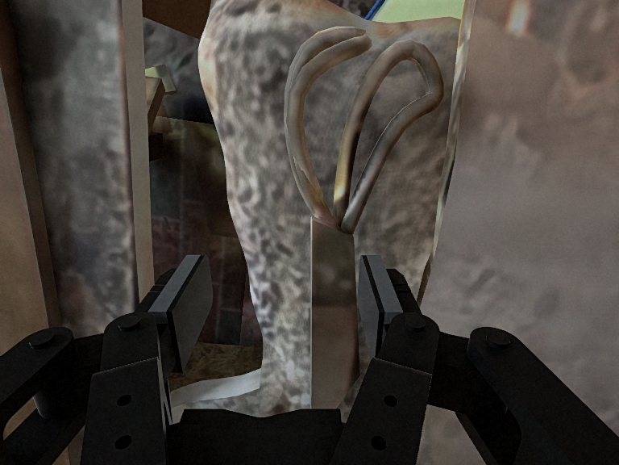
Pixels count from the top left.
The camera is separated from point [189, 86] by 88.9 cm.
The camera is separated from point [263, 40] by 17.7 cm.
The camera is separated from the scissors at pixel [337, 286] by 20.4 cm.
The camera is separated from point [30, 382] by 7.9 cm.
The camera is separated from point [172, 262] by 103.5 cm.
